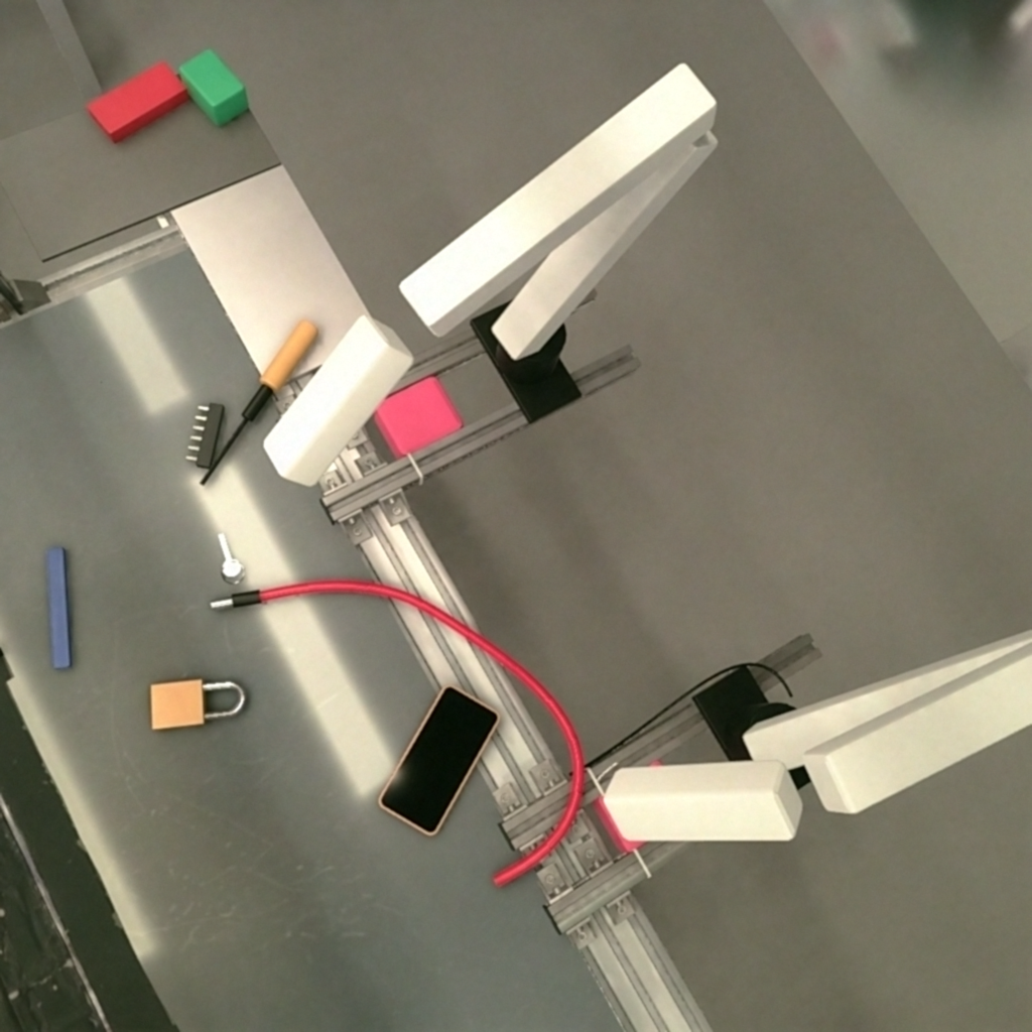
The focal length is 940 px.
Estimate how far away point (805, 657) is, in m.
1.075
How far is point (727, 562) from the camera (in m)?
1.912
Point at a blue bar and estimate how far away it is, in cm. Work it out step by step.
Location: (56, 619)
Opposite edges: (56, 547), (62, 668)
Apparent size = √((62 − 56)² + (668 − 547)²) = 121 px
Physical size ≈ 13.0 cm
Depth = focal length × physical size / apparent size = 940 × 13.0 / 121 = 101.0 cm
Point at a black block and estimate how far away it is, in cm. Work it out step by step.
Location: (204, 456)
Opposite edges: (198, 467), (212, 403)
Apparent size = √((212 − 198)² + (467 − 403)²) = 66 px
Physical size ≈ 7.6 cm
Depth = focal length × physical size / apparent size = 940 × 7.6 / 66 = 108.2 cm
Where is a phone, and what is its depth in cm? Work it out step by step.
Location: (454, 748)
Opposite edges: (404, 821), (475, 698)
Apparent size = √((475 − 404)² + (821 − 698)²) = 142 px
Physical size ≈ 14.8 cm
Depth = focal length × physical size / apparent size = 940 × 14.8 / 142 = 98.0 cm
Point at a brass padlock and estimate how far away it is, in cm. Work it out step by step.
Location: (174, 701)
Opposite edges: (151, 707), (245, 697)
Apparent size = √((245 − 151)² + (707 − 697)²) = 95 px
Physical size ≈ 9.5 cm
Depth = focal length × physical size / apparent size = 940 × 9.5 / 95 = 94.0 cm
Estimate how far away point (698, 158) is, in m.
0.802
